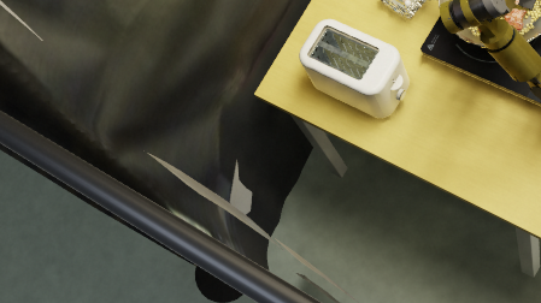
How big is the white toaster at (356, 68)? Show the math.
Actual size: about 26.5 cm
Endpoints: (304, 43), (405, 92)
Size in pixels = sqrt((405 - 304)^2 + (92 - 43)^2) = 112 px
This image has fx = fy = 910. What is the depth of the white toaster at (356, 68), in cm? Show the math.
Depth = focal length * actual size / size in pixels = 910 * 26.5 / 112 = 215.3 cm
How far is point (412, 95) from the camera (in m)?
2.18
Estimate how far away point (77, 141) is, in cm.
170.2
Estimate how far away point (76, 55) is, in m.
1.74
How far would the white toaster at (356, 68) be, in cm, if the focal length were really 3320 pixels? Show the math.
Depth = focal length * actual size / size in pixels = 3320 * 26.5 / 112 = 785.5 cm
